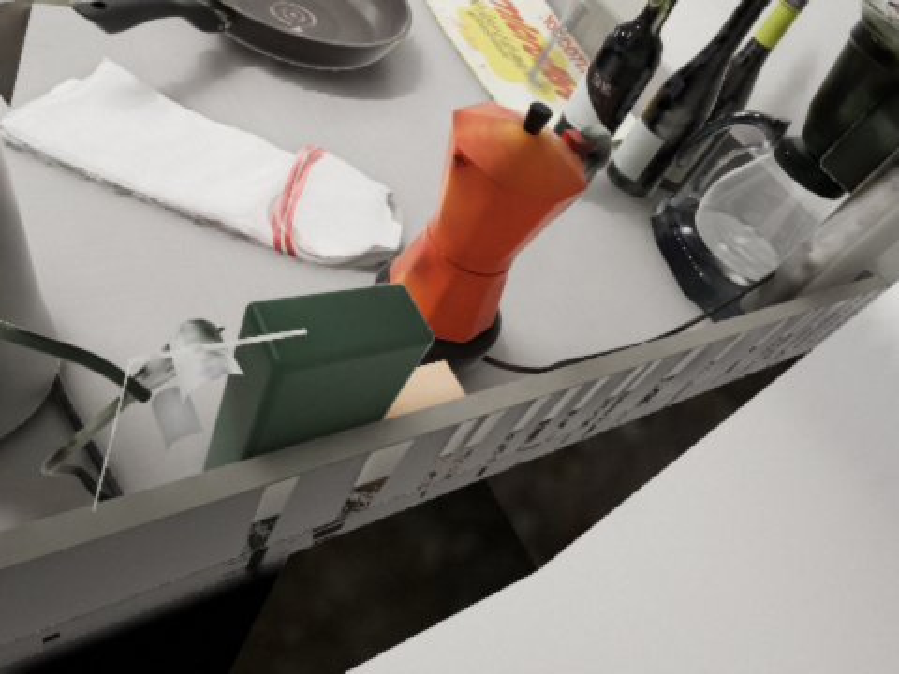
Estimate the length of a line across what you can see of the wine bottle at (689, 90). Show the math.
Physical size ≈ 7.0 cm
Edges: (670, 76), (713, 108)
Size in the image = sqrt((713 - 670)^2 + (108 - 76)^2) = 54 px
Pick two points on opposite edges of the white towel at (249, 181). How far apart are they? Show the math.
Physical size ≈ 35.7 cm
Edges: (43, 96), (400, 244)
Size in the image = sqrt((400 - 43)^2 + (244 - 96)^2) = 386 px
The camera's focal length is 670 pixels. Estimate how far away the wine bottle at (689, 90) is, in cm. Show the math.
Distance = focal length * physical size / size in the image = 670 * 7.0 / 54 = 86.9 cm
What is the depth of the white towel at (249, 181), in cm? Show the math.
Distance = focal length * physical size / size in the image = 670 * 35.7 / 386 = 62.0 cm
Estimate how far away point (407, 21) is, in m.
0.907
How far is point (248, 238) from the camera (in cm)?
62.3
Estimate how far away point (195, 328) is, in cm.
28.6
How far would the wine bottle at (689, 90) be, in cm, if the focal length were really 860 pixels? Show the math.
Distance = focal length * physical size / size in the image = 860 * 7.0 / 54 = 111.5 cm
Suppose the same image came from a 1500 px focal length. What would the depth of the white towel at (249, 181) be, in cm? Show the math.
Distance = focal length * physical size / size in the image = 1500 * 35.7 / 386 = 138.7 cm
